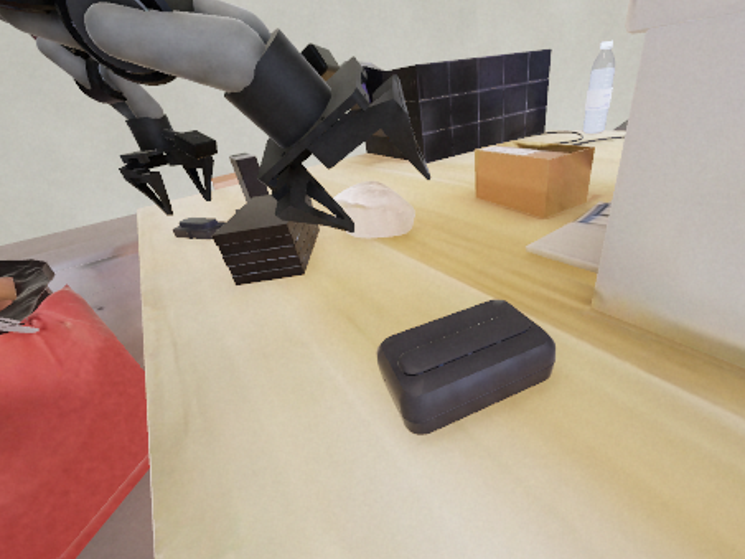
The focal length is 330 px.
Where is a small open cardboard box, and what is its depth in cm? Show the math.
Location: (520, 167)
Endpoints: (474, 174), (589, 183)
Size in the image = sqrt((589 - 474)**2 + (183 - 174)**2) = 115 px
True size ~ 18.3 cm
Distance from the camera = focal length * true size / size in the image = 330 * 18.3 / 115 = 52.5 cm
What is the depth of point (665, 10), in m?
0.185
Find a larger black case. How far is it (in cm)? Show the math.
Location: (490, 347)
Endpoints: (390, 394), (538, 325)
Size in the image = sqrt((538 - 390)**2 + (394 - 325)**2) = 163 px
True size ~ 11.3 cm
Distance from the camera = focal length * true size / size in the image = 330 * 11.3 / 163 = 22.9 cm
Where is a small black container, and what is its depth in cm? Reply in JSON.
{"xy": [188, 228], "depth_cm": 61.3}
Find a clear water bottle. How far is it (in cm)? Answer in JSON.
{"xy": [605, 66], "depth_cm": 88.8}
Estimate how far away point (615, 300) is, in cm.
28.0
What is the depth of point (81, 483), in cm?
84.4
